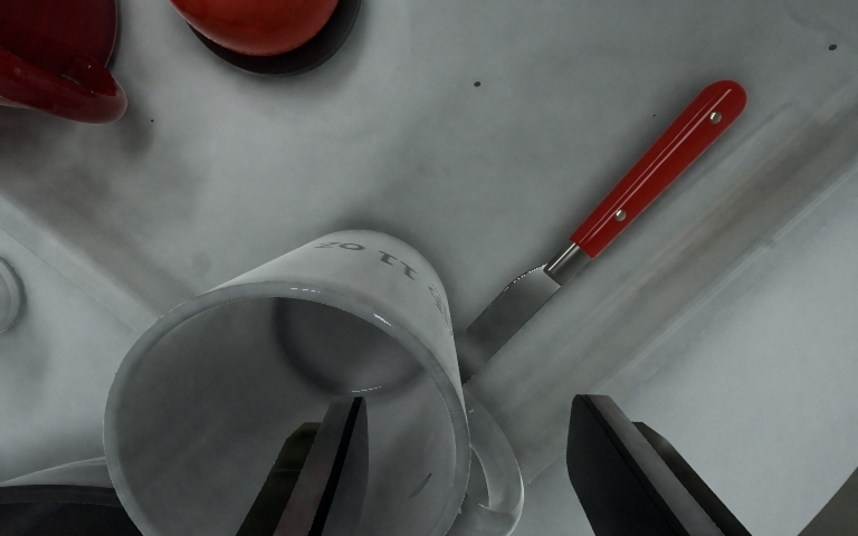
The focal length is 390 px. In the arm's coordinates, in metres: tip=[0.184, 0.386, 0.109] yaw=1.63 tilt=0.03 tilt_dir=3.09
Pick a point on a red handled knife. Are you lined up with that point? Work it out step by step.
Red handled knife: pixel (507, 308)
Spot straight below the gripper: (447, 306)
Error right in the image ≈ 0.026 m
Error up in the image ≈ 0.000 m
Image right, in the arm's axes = (cos(yaw), sin(yaw)) = (cos(1.63), sin(1.63)) = (-0.059, 0.998)
Image up, in the arm's axes = (-sin(yaw), cos(yaw)) = (-0.998, -0.059)
Move = error right * image right + error up * image up = 0.026 * (-0.059, 0.998) + 0.000 * (-0.998, -0.059) = (-0.002, 0.026) m
Target = tip + move = (0.184, 0.386) + (-0.002, 0.026) = (0.182, 0.412) m
Length of the move = sqrt((-0.002)^2 + 0.026^2) = 0.026 m
Lined up (within 0.02 m)? 0.026 >= 0.02, so no
